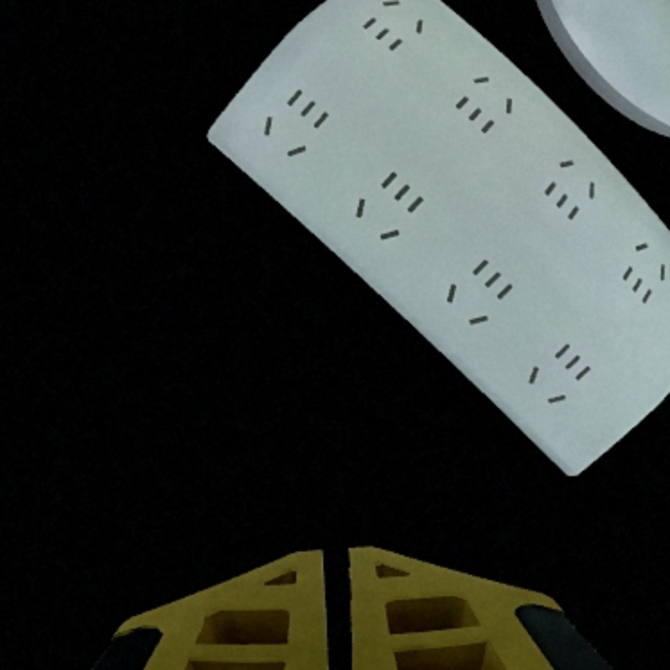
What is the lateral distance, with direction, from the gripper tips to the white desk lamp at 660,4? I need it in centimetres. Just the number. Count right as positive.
+15.7

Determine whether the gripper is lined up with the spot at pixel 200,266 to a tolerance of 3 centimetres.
no

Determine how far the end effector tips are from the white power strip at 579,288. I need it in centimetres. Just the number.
15.0

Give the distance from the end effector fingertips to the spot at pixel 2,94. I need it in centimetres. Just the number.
25.7

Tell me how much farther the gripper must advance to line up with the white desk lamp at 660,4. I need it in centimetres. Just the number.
17.5

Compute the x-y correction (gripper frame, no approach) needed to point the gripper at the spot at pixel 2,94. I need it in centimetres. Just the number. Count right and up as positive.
(-15.2, +8.8)

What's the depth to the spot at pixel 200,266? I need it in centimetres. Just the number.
23.8

